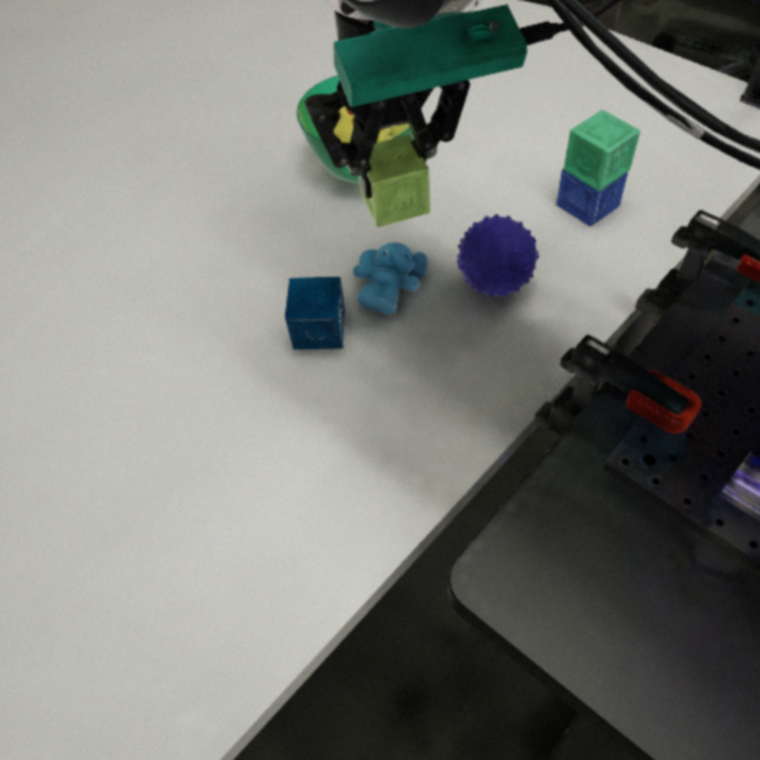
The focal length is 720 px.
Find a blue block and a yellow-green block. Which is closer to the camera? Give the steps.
Blue block: pixel (572, 195), depth ~ 83.4 cm
Yellow-green block: pixel (404, 197), depth ~ 65.7 cm
Depths: 65.7 < 83.4
Answer: yellow-green block
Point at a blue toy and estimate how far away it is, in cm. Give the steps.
Location: (384, 283)
Endpoints: (371, 310), (401, 242)
Apparent size = sqrt((401 - 371)**2 + (310 - 242)**2) = 74 px
True size ~ 8.6 cm
Distance from the camera = focal length * true size / apparent size = 720 * 8.6 / 74 = 83.7 cm
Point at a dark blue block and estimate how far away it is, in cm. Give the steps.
Location: (319, 304)
Endpoints: (315, 276), (315, 349)
Apparent size = 349 - 276 = 73 px
True size ~ 7.5 cm
Distance from the camera = focal length * true size / apparent size = 720 * 7.5 / 73 = 74.0 cm
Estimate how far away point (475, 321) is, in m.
0.769
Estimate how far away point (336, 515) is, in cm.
64.8
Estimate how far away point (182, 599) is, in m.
0.609
